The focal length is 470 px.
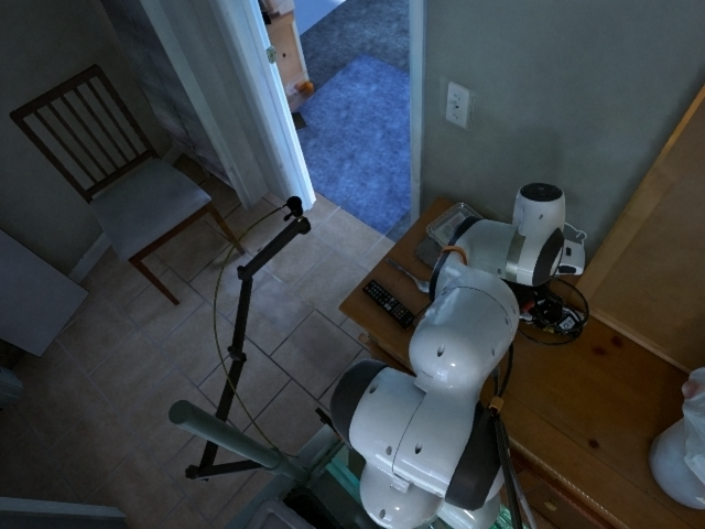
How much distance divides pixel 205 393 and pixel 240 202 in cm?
107.7

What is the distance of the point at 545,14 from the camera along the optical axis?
2.796 ft

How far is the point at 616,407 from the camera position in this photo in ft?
3.556

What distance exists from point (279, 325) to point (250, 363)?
0.709ft

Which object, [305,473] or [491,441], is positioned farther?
[305,473]

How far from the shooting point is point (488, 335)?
54.2 cm

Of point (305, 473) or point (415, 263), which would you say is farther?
point (415, 263)

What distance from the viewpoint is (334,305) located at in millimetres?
2268

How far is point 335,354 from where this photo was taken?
214.5cm

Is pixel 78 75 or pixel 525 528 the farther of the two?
pixel 78 75

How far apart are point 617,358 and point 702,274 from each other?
0.313 m

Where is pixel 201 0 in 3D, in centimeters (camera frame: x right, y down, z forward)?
(-53.5, -93.1, 166.6)

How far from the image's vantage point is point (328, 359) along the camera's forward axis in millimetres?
2136

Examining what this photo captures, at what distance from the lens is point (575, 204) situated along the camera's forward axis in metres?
1.140

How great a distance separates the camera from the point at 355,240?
243.9 cm

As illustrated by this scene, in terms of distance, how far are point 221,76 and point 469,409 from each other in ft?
6.210

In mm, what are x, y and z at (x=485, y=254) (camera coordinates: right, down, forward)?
(225, -18, 800)
